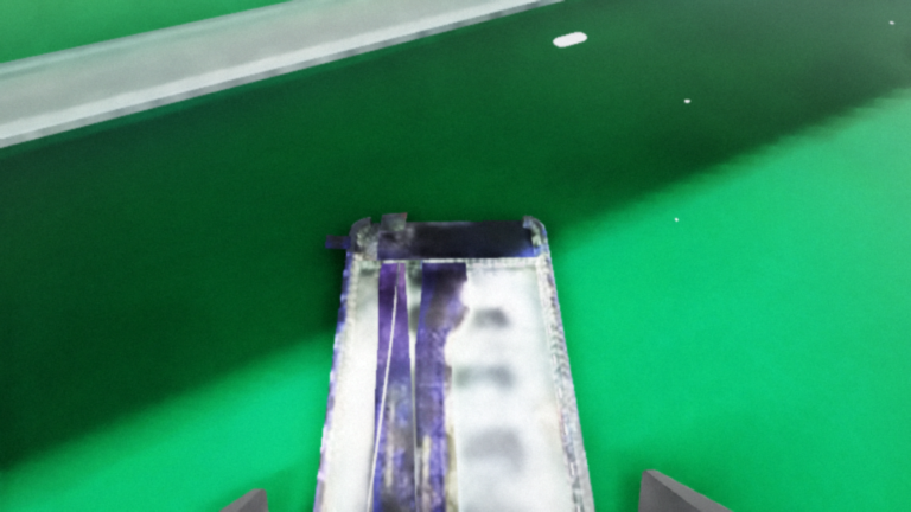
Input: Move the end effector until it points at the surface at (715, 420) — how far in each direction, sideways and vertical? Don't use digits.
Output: Eighty-three millimetres right and one millimetre up
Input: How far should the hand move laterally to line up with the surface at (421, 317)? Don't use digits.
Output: Ten millimetres left
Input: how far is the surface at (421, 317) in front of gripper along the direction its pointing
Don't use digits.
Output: Fifty millimetres
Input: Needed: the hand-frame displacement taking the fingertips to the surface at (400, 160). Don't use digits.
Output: Twenty-one millimetres left, eighty millimetres up and one hundred ten millimetres forward
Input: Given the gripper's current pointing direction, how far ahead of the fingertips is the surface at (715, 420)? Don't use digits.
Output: Thirty millimetres
